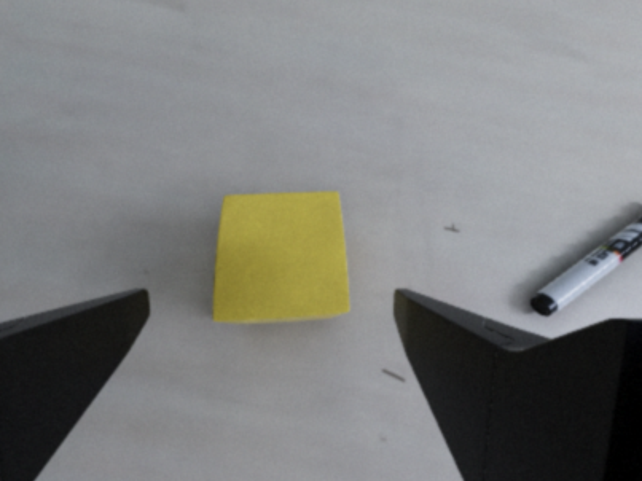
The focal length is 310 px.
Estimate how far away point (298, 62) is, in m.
0.27
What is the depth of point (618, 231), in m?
0.23
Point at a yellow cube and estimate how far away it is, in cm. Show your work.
Location: (279, 260)
Endpoints: (215, 259), (345, 255)
Size in pixels = sqrt((345 - 215)^2 + (259 - 255)^2) = 130 px
True size ≈ 6.1 cm
Depth = focal length * true size / size in pixels = 310 * 6.1 / 130 = 14.5 cm
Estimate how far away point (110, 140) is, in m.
0.22
